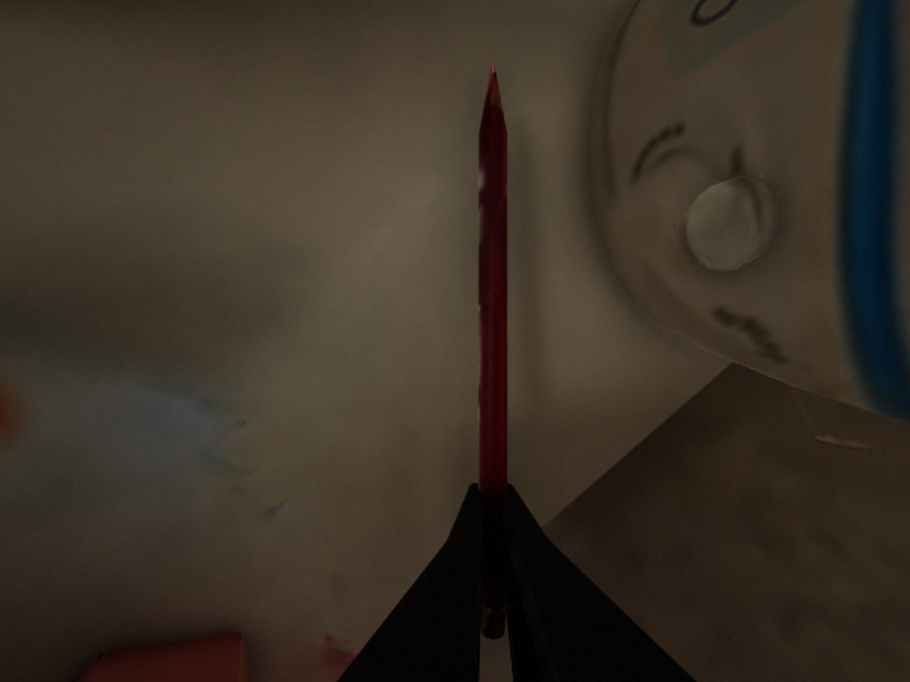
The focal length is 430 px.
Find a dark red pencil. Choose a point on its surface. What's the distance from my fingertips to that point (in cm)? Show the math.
Where the fingertips would meet: pixel (490, 500), depth ≈ 13.2 cm
Dark red pencil: pixel (494, 230), depth ≈ 11.8 cm
Ahead = object depth − fingertip depth = 11.8 − 13.2 = -1.4 cm
Right of the fingertips ≈ 0.0 cm
Down from the fingertips ≈ -8.0 cm
Distance = √(ahead² + right² + down²) = √((-1.4)² + 0.0² + (-8.0)²) = 8.1 cm
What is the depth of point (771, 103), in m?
0.100
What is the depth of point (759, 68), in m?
0.101
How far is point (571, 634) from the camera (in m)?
0.067
